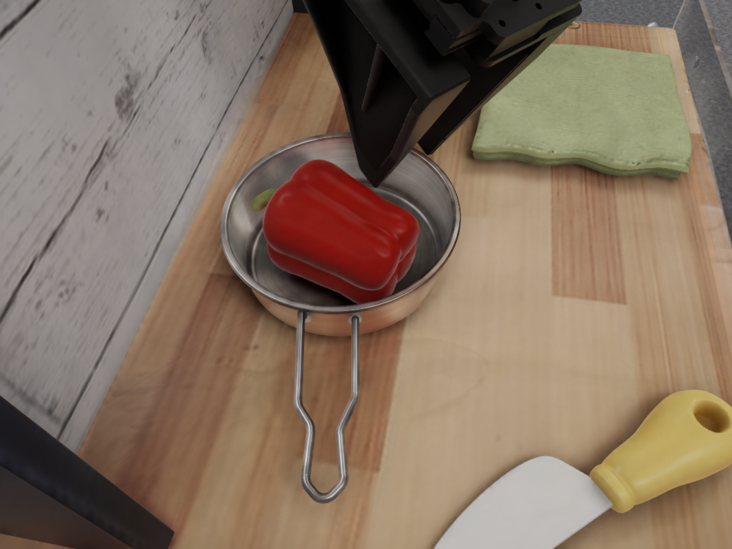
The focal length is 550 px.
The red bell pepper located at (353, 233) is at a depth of 20.1 centimetres.
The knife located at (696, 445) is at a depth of 17.4 centimetres.
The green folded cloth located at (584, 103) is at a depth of 28.7 centimetres.
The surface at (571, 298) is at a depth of 22.9 centimetres.
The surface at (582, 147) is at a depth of 26.8 centimetres.
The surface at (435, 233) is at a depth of 25.1 centimetres.
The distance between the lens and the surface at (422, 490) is 18.7 centimetres.
